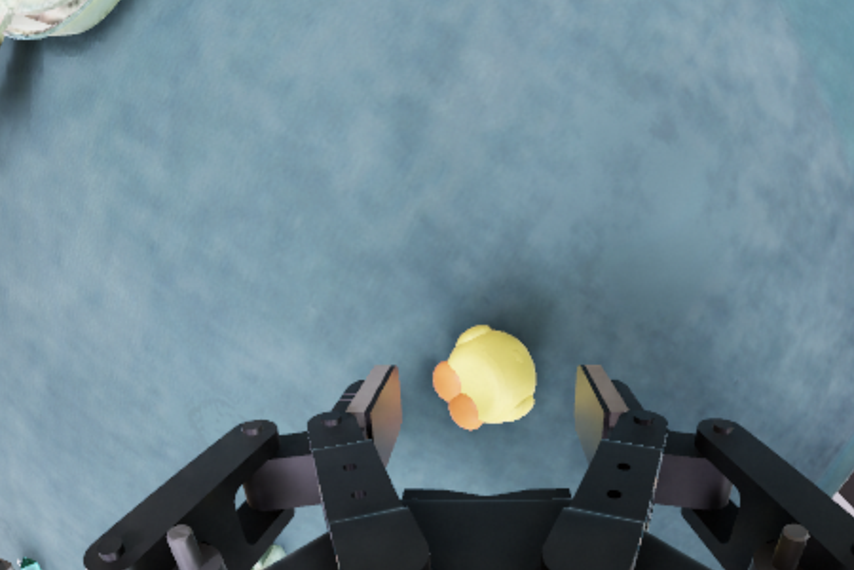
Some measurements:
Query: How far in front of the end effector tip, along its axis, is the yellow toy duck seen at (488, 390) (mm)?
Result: Something like 6 millimetres.
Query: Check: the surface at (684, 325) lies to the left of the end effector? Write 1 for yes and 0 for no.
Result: 0
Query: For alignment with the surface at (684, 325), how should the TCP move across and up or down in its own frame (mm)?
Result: It's 76 millimetres right and 14 millimetres up.
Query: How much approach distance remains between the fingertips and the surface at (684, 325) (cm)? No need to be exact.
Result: Still 3 centimetres.
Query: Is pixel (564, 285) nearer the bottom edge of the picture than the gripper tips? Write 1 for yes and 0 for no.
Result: 0.
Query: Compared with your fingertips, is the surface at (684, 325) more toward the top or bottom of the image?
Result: The surface at (684, 325) is nearer the top of the image than the fingertips.
